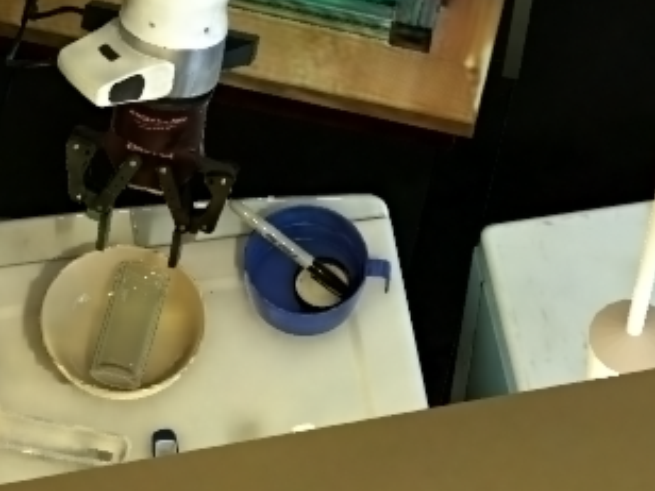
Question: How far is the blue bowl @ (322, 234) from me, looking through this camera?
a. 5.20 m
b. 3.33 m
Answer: b.

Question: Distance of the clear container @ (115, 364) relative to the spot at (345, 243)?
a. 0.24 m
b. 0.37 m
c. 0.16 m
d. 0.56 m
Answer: a.

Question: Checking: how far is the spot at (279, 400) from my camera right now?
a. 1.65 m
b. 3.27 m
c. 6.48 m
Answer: b.

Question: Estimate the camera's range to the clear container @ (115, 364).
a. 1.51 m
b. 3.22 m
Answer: b.

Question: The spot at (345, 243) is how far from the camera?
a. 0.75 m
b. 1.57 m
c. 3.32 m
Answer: c.

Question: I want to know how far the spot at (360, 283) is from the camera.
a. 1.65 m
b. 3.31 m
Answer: b.

